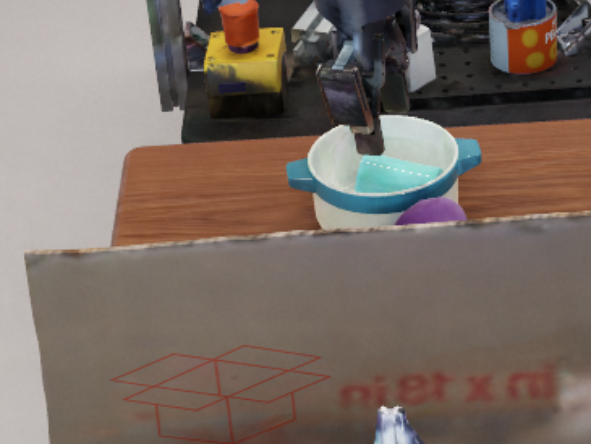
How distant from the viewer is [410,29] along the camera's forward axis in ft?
5.32

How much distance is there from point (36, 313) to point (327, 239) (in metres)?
0.22

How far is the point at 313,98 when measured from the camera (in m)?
1.95

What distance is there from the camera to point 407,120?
169.6 cm

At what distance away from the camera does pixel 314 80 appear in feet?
6.50

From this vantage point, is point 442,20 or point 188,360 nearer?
point 188,360

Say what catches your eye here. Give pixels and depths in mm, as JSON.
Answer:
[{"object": "blue flower-shaped block", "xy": [530, 4], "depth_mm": 1910}, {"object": "yellow box", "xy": [253, 89], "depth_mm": 1916}]

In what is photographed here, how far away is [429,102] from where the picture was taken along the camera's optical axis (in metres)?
1.91

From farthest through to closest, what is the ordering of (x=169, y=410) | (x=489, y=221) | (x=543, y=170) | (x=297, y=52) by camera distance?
(x=297, y=52) → (x=543, y=170) → (x=169, y=410) → (x=489, y=221)

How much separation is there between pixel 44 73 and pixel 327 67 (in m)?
2.07

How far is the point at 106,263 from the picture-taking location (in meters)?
1.39

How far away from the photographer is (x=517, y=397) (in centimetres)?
149.5

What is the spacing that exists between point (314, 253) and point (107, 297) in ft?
0.49

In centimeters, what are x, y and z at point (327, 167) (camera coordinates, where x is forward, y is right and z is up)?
(169.7, 2.8, 4.6)

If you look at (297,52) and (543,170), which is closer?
(543,170)

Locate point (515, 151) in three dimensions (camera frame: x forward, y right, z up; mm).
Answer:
(1751, 192, 62)

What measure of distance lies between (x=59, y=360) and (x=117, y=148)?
6.121 feet

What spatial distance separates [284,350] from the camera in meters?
1.45
